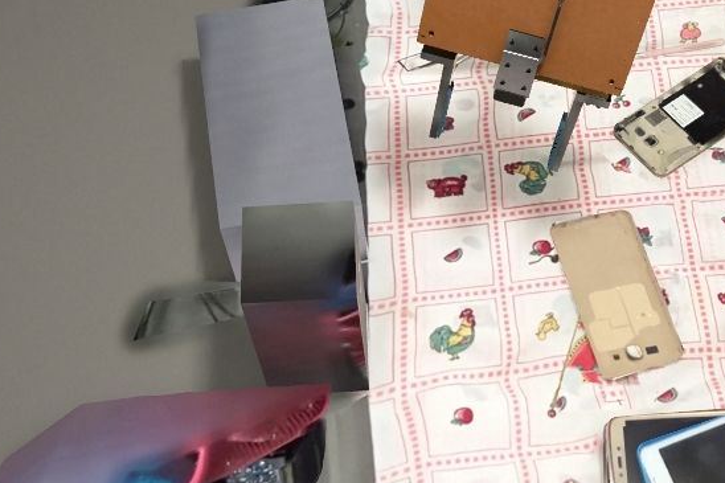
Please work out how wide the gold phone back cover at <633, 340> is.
Approximately 77 mm.
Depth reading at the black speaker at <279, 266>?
It's roughly 867 mm from the lens.
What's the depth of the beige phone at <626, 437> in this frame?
The depth is 923 mm.
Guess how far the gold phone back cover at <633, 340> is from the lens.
Roughly 1007 mm.
